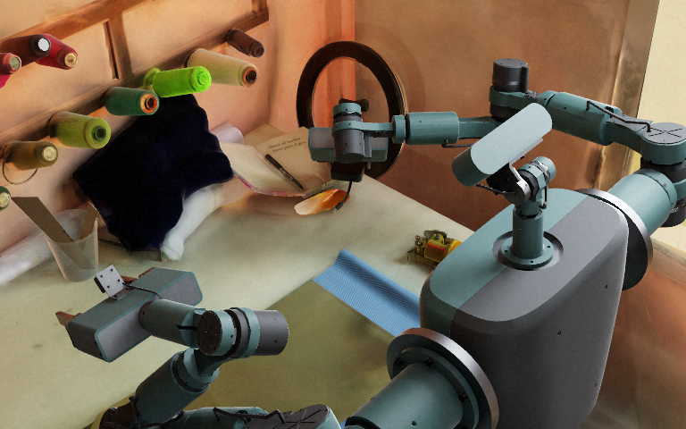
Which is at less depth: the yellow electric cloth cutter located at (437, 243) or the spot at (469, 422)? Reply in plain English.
It looks like the spot at (469, 422) is nearer.

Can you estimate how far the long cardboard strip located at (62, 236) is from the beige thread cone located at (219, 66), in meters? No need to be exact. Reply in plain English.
Estimated: 0.4 meters.

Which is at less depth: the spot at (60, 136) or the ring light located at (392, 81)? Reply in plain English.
Pretty sure it's the spot at (60, 136).

